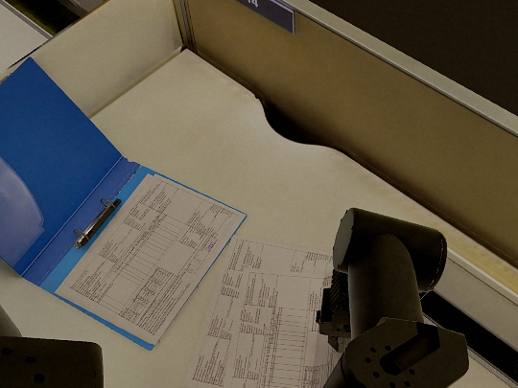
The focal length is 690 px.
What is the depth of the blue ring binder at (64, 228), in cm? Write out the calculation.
Actual size ≈ 31.1 cm
Edges: (27, 280), (119, 153)
Apparent size = √((119 − 27)² + (280 − 153)²) = 157 px
Distance from the camera = focal length × actual size / apparent size = 690 × 31.1 / 157 = 136.7 cm
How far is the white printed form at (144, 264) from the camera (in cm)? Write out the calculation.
Actual size ≈ 29.4 cm
Edges: (107, 318), (195, 192)
Apparent size = √((195 − 107)² + (318 − 192)²) = 154 px
Distance from the camera = focal length × actual size / apparent size = 690 × 29.4 / 154 = 131.7 cm
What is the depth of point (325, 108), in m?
1.338
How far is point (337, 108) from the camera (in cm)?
130.9
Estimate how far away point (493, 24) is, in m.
2.586
